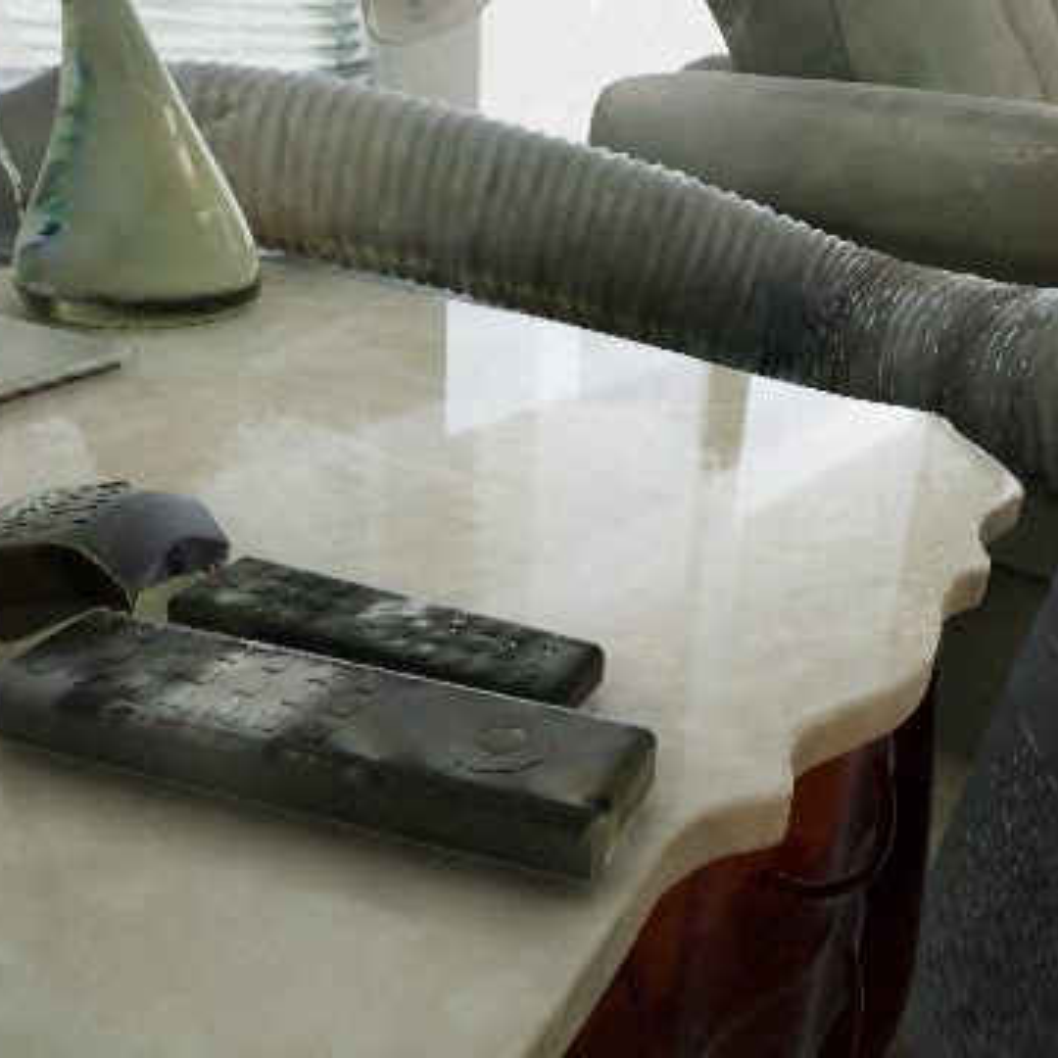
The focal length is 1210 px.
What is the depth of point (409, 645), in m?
0.372
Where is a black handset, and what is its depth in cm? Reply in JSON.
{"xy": [163, 536], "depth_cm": 38.4}
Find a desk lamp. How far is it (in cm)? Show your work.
Pixel: (168, 236)
Endpoints: (138, 15), (138, 328)
Size in the image = 328 − 15 = 313 px
Real size ≈ 17.9 cm
Distance from the camera = focal length × real size / size in the image = 1210 × 17.9 / 313 = 69.2 cm
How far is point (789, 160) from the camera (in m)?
1.151
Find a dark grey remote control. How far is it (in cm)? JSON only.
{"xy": [236, 727], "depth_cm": 31.5}
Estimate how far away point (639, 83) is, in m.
1.265
